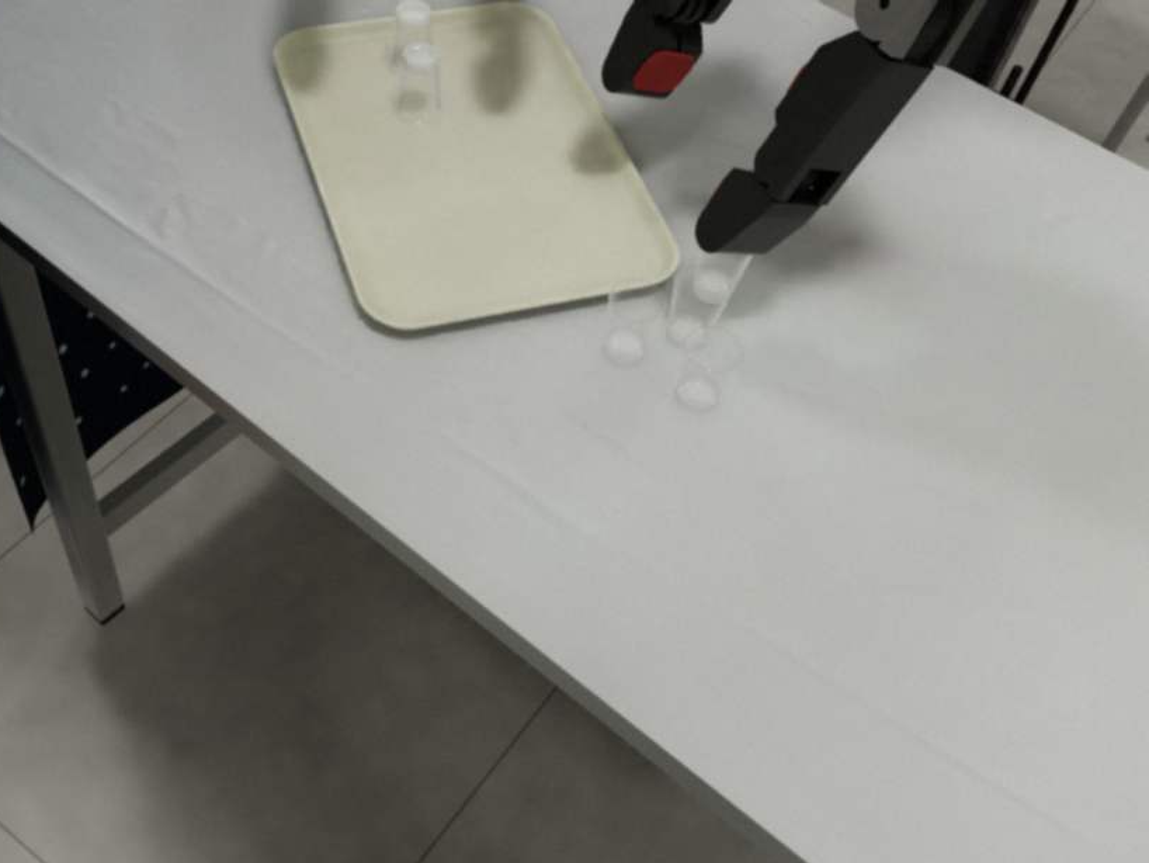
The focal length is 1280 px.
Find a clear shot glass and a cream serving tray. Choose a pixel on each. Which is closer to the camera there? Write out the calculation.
Clear shot glass: at (641, 319), depth ≈ 74.8 cm
Cream serving tray: at (524, 149), depth ≈ 85.1 cm
Comparison: 74.8 < 85.1
Closer: clear shot glass
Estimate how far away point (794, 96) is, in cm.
64.7
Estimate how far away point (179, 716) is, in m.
1.390
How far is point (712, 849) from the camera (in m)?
1.340
